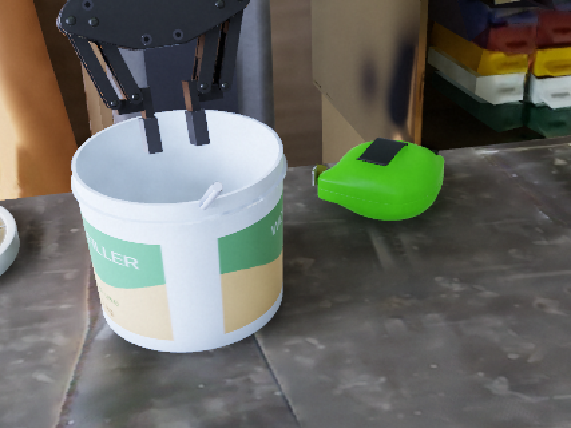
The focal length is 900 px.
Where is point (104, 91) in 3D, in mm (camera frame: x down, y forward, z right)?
(-57, 419, -84)

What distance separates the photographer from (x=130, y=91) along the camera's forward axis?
1.387 feet

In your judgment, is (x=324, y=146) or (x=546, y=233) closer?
(x=546, y=233)

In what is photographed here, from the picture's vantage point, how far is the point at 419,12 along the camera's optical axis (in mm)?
1246

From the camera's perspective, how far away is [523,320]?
0.479 metres

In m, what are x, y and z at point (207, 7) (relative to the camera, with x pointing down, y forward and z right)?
(-0.097, 0.425, -0.037)

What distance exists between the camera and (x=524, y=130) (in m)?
1.525

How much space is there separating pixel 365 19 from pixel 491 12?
20.3 centimetres

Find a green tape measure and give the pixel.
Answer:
[384,187]

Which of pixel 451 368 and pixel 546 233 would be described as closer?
pixel 451 368

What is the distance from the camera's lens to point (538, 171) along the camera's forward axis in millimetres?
619

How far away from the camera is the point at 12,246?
0.543 metres

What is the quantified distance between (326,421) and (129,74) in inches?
7.34

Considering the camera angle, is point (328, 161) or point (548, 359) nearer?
point (548, 359)

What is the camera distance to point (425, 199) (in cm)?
56.1

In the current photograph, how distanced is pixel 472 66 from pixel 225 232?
40.98 inches

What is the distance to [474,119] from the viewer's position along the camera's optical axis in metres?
1.571

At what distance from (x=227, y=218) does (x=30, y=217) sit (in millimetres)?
214
